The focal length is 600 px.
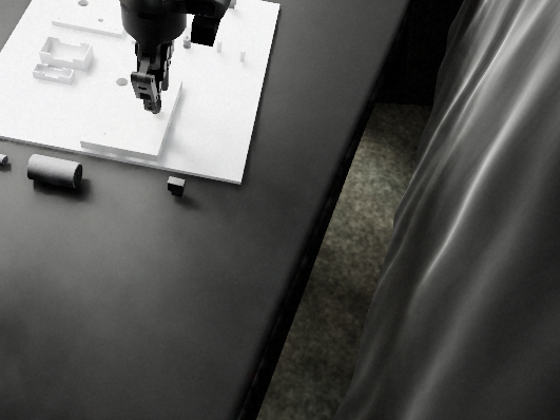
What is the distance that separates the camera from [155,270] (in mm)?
714

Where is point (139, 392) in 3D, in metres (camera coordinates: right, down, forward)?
(-0.148, 0.192, 0.632)

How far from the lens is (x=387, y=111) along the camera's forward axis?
198.1 cm

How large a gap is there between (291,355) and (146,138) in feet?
2.716

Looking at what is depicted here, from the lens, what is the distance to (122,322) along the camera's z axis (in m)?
0.672

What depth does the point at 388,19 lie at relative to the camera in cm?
104.5

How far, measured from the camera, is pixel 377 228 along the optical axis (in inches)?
67.39

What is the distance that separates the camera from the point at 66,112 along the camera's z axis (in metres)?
0.824

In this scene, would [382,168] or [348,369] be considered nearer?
[348,369]

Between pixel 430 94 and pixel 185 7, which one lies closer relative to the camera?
pixel 185 7

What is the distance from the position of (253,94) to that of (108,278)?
0.355 m

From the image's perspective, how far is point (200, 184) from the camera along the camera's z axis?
79.4 cm

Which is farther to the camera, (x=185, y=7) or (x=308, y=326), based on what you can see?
(x=308, y=326)

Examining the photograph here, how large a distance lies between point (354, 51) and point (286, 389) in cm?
81.0

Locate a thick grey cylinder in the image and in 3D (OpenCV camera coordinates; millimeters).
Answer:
[39, 168], at (-297, -52, 737)

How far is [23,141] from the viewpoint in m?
0.791

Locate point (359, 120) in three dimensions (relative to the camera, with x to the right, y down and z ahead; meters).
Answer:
(0.117, -0.132, 0.902)

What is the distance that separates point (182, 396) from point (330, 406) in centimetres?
84.3
